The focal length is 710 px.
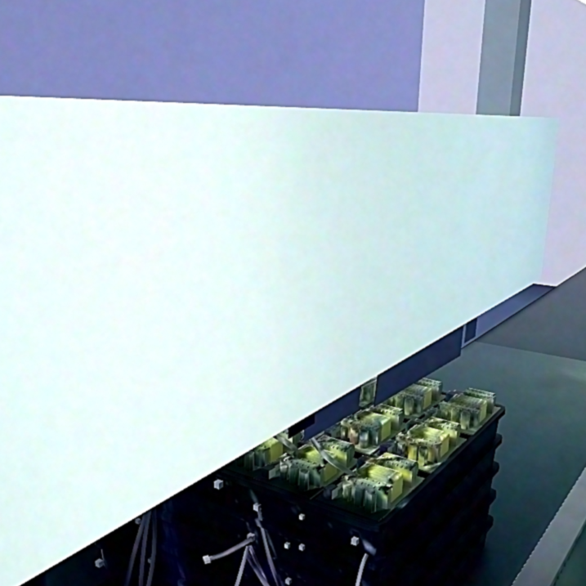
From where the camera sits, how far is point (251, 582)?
765 mm

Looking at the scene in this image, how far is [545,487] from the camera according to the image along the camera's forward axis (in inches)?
45.69

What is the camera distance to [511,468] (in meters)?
1.224

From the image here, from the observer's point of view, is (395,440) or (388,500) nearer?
(388,500)

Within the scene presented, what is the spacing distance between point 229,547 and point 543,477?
2.133 ft

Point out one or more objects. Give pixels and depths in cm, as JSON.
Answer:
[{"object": "circuit board", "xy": [418, 437], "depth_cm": 79.8}]

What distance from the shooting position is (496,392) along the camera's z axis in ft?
5.186

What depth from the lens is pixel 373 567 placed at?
66.7 centimetres

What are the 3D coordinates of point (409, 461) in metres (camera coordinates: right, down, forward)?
(0.122, 0.176, 0.738)

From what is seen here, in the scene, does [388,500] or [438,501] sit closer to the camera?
[388,500]

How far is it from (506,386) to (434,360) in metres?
1.317

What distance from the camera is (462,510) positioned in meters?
0.855

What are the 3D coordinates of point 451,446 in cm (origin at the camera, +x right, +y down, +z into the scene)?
(18.4, 17.9, 82.5)

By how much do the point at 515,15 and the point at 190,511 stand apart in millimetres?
640

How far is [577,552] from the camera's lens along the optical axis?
0.981 meters

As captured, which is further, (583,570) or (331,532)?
(583,570)

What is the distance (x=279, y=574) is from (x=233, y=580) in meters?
0.066

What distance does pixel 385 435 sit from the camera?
84.2 cm
